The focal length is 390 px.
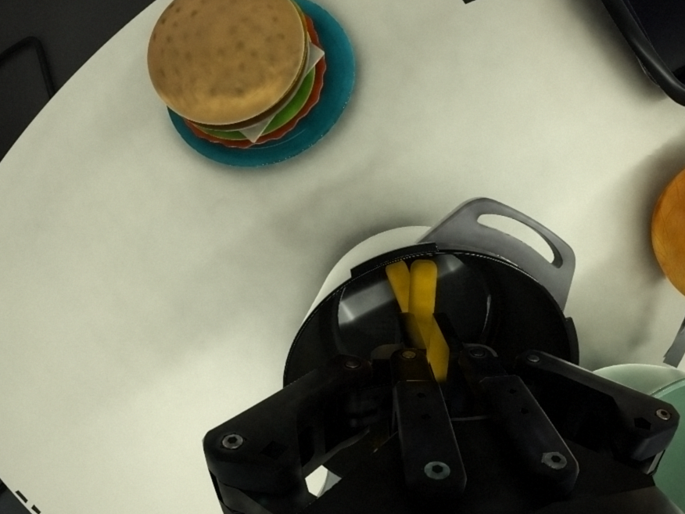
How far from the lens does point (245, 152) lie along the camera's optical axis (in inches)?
7.63

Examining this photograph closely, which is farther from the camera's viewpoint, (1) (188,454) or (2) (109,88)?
(1) (188,454)

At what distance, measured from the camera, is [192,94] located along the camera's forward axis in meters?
0.132

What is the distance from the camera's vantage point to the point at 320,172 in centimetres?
20.3

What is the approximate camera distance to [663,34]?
171 millimetres

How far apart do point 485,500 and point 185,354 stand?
209 millimetres

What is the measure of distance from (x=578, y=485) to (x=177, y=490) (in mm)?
301

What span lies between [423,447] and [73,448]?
0.334 meters

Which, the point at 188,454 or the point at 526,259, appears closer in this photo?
the point at 526,259

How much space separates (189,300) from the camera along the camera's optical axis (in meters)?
0.221

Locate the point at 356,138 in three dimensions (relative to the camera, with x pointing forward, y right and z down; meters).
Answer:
(0.199, 0.007, -0.062)

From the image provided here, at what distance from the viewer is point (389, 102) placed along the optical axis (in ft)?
0.638

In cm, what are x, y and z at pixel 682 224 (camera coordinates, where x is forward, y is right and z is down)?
(15.7, 18.5, -1.8)

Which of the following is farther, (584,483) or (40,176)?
(40,176)

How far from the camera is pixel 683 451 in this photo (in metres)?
0.180

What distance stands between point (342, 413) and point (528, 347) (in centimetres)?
10.6

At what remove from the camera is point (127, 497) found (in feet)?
0.870
